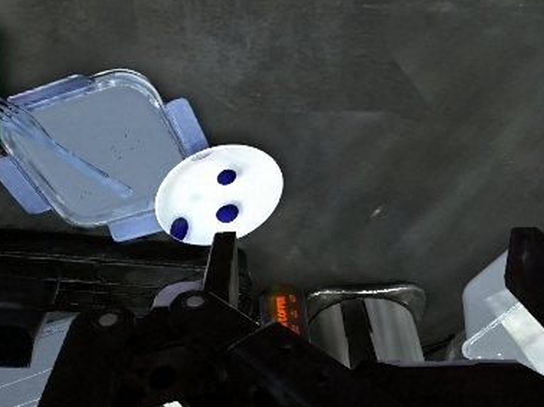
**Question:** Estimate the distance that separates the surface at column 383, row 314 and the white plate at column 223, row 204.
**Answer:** About 26.7 cm.

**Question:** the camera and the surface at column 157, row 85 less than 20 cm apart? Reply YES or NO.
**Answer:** NO.

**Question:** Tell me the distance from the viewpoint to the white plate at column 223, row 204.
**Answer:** About 55.0 cm.

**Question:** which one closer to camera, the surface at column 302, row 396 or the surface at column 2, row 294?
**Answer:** The surface at column 302, row 396.

